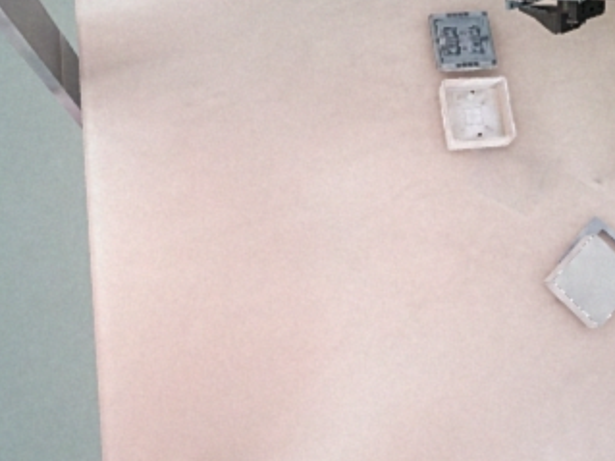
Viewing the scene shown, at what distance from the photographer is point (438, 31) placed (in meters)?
0.931

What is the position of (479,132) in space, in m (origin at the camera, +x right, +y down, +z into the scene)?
(0.226, -0.130, 0.894)

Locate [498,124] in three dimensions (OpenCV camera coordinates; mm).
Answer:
(258, -144, 913)

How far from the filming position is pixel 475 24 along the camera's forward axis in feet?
3.064

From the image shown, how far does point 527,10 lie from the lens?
81.5cm

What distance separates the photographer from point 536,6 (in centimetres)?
82.3

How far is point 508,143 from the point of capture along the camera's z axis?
90.1 centimetres

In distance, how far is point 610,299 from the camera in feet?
2.700

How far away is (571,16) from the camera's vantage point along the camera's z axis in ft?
2.483

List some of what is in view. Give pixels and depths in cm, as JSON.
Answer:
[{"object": "grey switch module", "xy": [463, 39], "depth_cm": 92.9}, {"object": "empty white back box", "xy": [486, 110], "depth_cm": 91.7}]

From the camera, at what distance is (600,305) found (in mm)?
823
